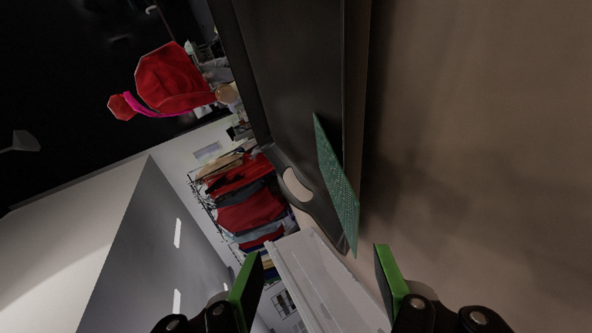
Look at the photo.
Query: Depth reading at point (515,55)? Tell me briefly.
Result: Around 8cm.
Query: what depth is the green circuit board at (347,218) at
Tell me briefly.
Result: Maybe 19cm.
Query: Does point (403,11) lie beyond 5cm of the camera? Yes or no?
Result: yes
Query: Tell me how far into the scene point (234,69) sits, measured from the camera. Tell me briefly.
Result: Maybe 36cm.
